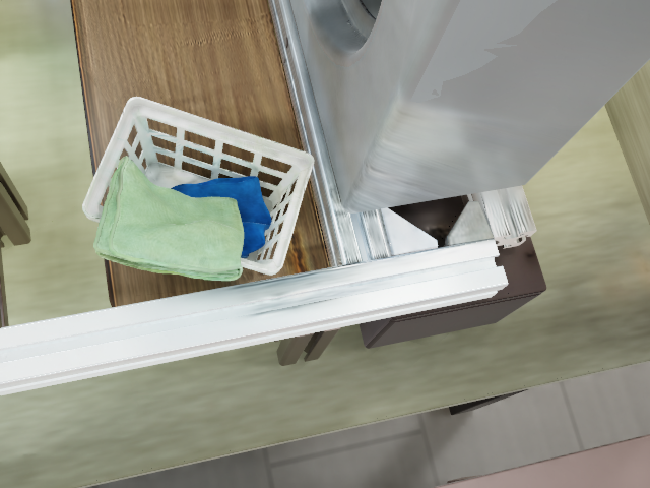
Determine the distance from the green hand towel near (191, 234) to the white basket near (265, 147). Use m.
I get 0.095 meters.

Find which of point (392, 470) and the green hand towel near (191, 234) lies farther from the camera.
That would be point (392, 470).

Find the real distance, not the image one, between point (637, 1) and point (475, 423). Use m.
Around 1.196 meters.

Say which is nearer to the lens: point (616, 401) or point (154, 92).
Point (154, 92) is closer to the camera.

Depth to the white basket near (265, 147), please. Use m.
Maybe 0.570 meters.

What distance separates point (430, 185) from the camera in m?
It's roughly 0.560 meters from the lens.

Point (637, 1) vs point (200, 143), which is nearer the lens?
Looks like point (637, 1).

Based on this photo, what's the distance between point (392, 470) and point (430, 185) in m?
Estimated: 0.972 meters.

